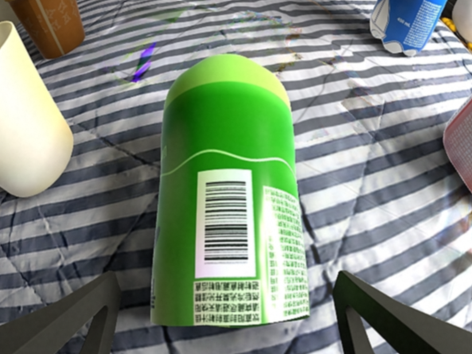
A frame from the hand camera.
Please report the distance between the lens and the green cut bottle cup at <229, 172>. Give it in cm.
9 cm.
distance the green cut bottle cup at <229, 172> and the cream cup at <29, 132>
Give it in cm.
11 cm.
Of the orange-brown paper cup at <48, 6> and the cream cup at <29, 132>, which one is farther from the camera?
The orange-brown paper cup.
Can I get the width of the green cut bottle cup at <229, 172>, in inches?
2 in.
